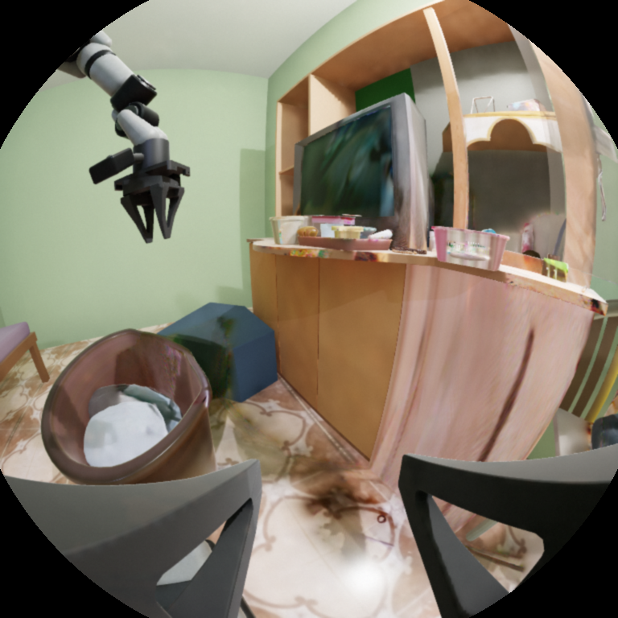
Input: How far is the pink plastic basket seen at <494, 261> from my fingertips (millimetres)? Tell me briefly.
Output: Approximately 407mm.
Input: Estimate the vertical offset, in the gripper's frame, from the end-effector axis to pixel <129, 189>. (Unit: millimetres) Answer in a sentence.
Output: You need 225mm up.
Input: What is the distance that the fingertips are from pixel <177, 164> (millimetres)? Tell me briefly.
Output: Looks like 350mm.
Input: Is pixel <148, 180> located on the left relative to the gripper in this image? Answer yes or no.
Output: Yes.
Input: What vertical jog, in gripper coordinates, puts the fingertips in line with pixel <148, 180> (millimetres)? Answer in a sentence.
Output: Go 231mm up.
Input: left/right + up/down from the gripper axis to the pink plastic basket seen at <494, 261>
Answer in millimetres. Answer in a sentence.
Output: Move 299mm right and 150mm up.
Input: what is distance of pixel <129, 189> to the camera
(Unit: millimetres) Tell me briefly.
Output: Maybe 228mm.
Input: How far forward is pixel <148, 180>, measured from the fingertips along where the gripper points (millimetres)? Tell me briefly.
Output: About 146mm.
